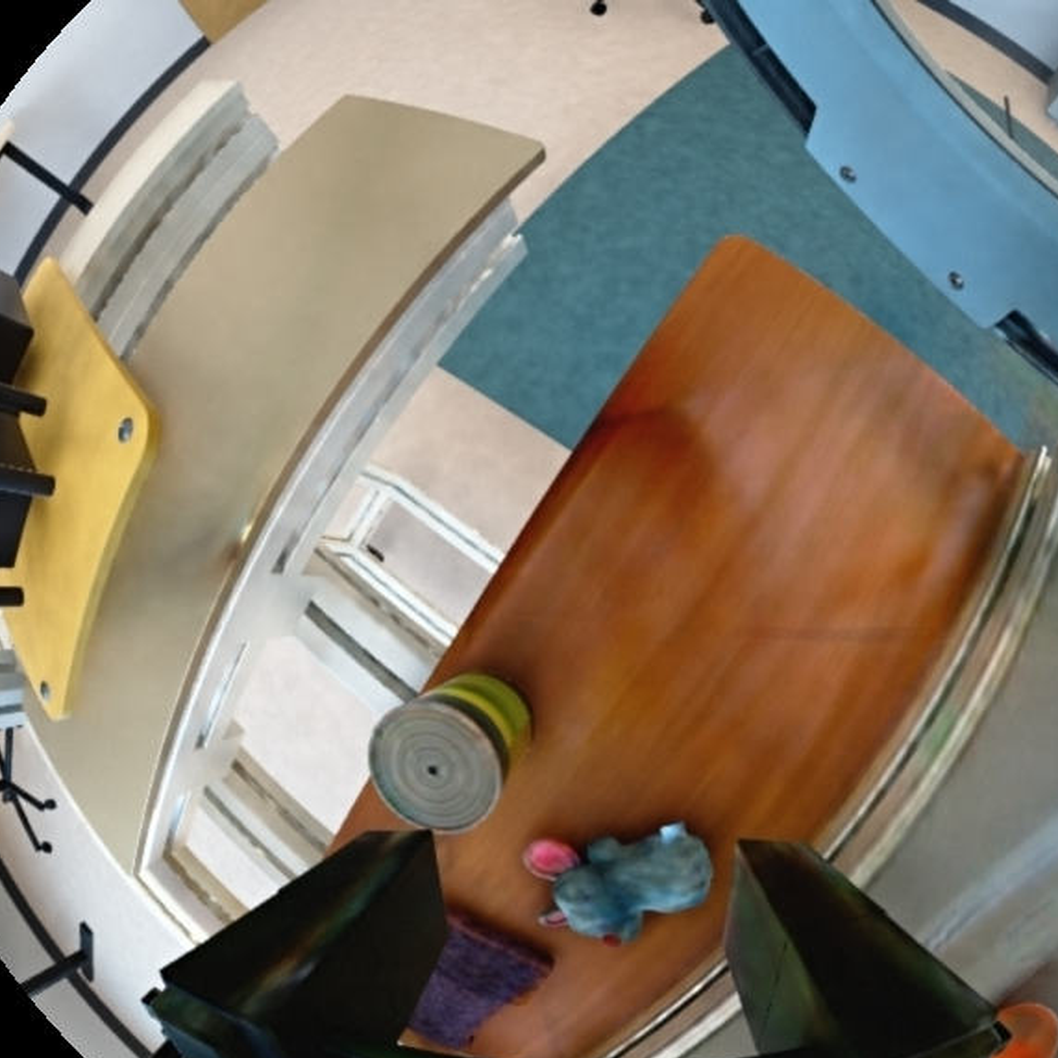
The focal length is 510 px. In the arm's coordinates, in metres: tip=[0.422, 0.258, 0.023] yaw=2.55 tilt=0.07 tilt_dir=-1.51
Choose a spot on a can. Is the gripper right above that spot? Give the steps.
Can: pixel (431, 770)
Spot straight below the gripper: (609, 715)
Gap right in the image: about -0.050 m
Gap up in the image: about -0.005 m
Image right, in the arm's axes = (cos(yaw), sin(yaw)) = (cos(2.55), sin(2.55)) = (-0.830, 0.558)
Image up, in the arm's axes = (-sin(yaw), cos(yaw)) = (-0.558, -0.830)
Move = gap right * image right + gap up * image up = -0.050 * (-0.830, 0.558) + (-0.005) * (-0.558, -0.830) = (0.044, -0.024) m
Goal = tip + move = (0.422, 0.258) + (0.044, -0.024) = (0.466, 0.234) m
Distance to move = sqrt(0.044^2 + (-0.024)^2) = 0.050 m
Lined up (within 0.02 m)? 0.050 >= 0.02, so no
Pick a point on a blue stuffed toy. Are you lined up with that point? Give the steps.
Blue stuffed toy: pixel (618, 909)
Spot straight below the gripper: (609, 715)
Gap right in the image: about 0.005 m
Gap up in the image: about -0.075 m
Image right, in the arm's axes = (cos(yaw), sin(yaw)) = (cos(2.55), sin(2.55)) = (-0.830, 0.558)
Image up, in the arm's axes = (-sin(yaw), cos(yaw)) = (-0.558, -0.830)
Move = gap right * image right + gap up * image up = 0.005 * (-0.830, 0.558) + (-0.075) * (-0.558, -0.830) = (0.038, 0.065) m
Goal = tip + move = (0.422, 0.258) + (0.038, 0.065) = (0.460, 0.323) m
Distance to move = sqrt(0.038^2 + 0.065^2) = 0.075 m
Lined up (within 0.02 m)? 0.075 >= 0.02, so no
